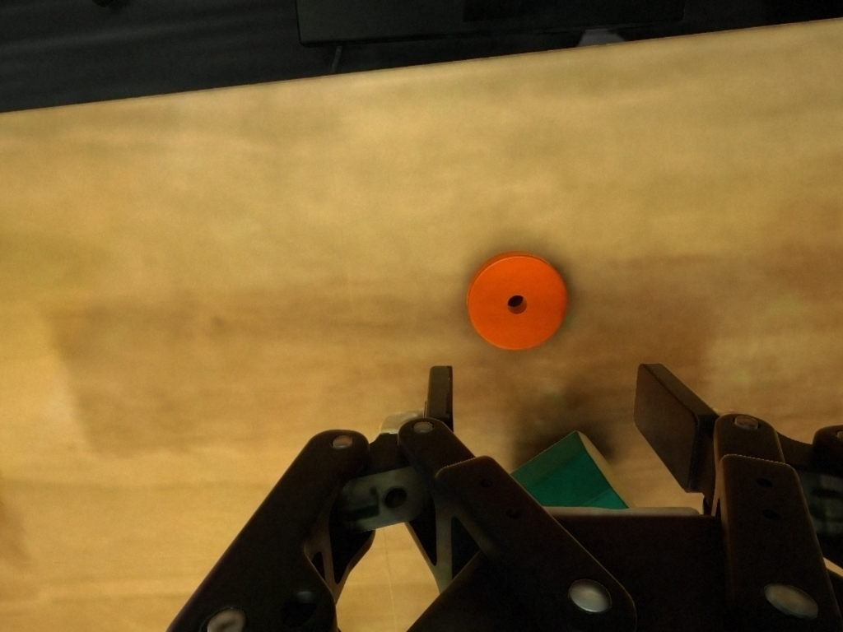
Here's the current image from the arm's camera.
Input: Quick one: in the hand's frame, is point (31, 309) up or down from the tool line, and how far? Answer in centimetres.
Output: up by 1.2
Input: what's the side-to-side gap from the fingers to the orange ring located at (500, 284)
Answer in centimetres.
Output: left by 1.1
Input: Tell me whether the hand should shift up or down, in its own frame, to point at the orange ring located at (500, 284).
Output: up
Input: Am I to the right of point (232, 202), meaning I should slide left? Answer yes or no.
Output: Yes.
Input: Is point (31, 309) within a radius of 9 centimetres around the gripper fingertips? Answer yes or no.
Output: No.
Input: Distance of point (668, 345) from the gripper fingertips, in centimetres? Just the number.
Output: 6.8
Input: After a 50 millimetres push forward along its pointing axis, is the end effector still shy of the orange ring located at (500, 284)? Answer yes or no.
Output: No.
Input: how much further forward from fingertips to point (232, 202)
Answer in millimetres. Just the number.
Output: 38
